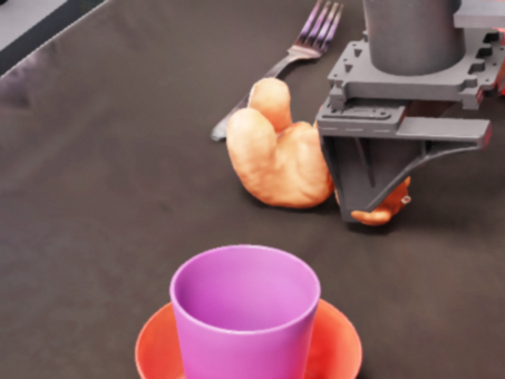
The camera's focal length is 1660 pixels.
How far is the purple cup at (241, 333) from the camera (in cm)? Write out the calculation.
Actual size ≈ 6.7 cm
Edge pixels: (177, 333), (311, 333)
Size in the image = 311 - 177 = 134 px
Depth = focal length · actual size / size in the image = 1660 · 6.7 / 134 = 83.0 cm
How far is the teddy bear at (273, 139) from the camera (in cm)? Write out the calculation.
Actual size ≈ 8.6 cm
Edge pixels: (257, 82), (292, 207)
Size in the image = √((292 - 257)² + (207 - 82)²) = 130 px
Depth = focal length · actual size / size in the image = 1660 · 8.6 / 130 = 109.8 cm
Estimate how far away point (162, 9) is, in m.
1.26
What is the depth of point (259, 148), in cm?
101.5
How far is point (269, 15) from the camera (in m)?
1.27
